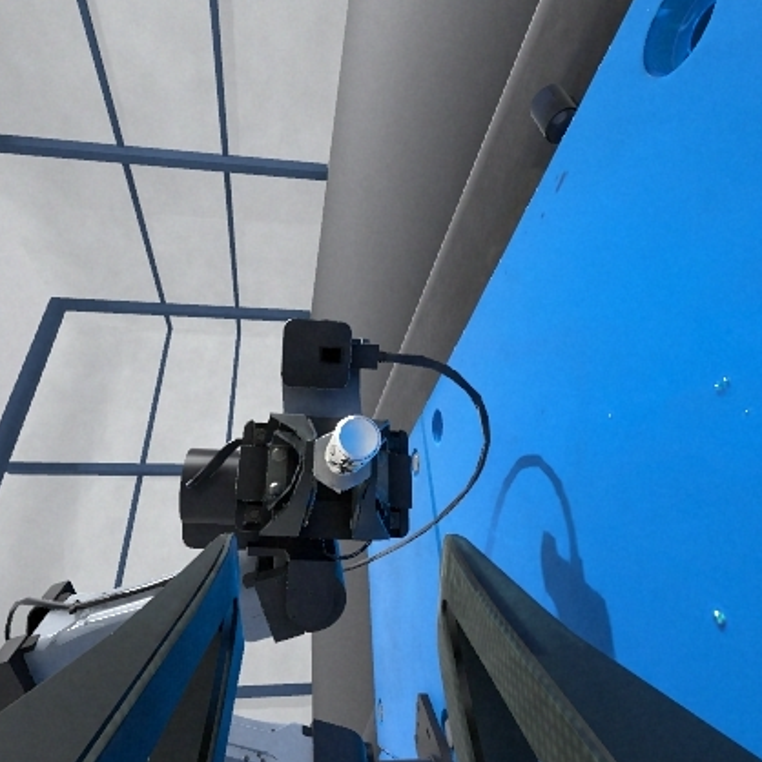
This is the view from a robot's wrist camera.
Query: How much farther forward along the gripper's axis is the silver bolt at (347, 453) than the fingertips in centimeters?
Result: Approx. 5.5 centimeters
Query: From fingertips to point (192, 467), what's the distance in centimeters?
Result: Approx. 26.0 centimeters
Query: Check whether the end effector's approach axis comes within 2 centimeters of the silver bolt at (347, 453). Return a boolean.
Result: True
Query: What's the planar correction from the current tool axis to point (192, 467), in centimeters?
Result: Left: 10.2 centimeters, down: 11.9 centimeters
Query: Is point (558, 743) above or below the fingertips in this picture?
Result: Below
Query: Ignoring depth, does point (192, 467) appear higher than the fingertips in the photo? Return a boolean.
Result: True
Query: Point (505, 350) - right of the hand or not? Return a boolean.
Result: True
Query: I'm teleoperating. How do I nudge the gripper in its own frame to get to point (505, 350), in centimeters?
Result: Right: 13.8 centimeters, down: 5.2 centimeters, forward: 27.1 centimeters
